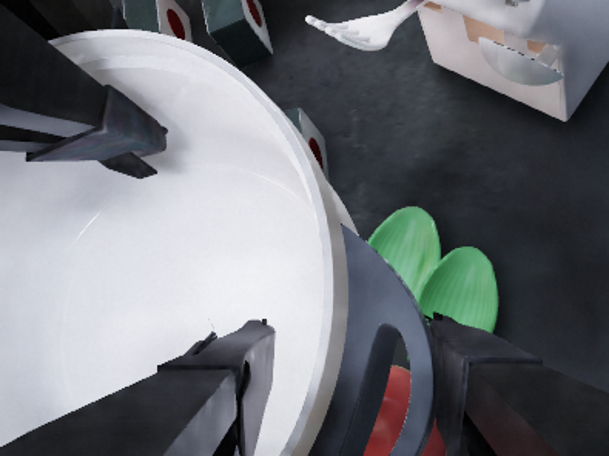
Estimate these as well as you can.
closest to lens, pixel (33, 350) or pixel (585, 125) ... Pixel (33, 350)
dist the toy fork near (384, 25) to pixel (373, 103) ... 80 mm
estimated 3D distance, pixel (145, 251) to pixel (71, 193) ... 28 mm
the toy fork near (384, 25) or pixel (373, 103) farther away ... Pixel (373, 103)
measured distance pixel (111, 387) to pixel (90, 0) ... 102 mm
viewer distance to pixel (145, 251) ... 193 mm
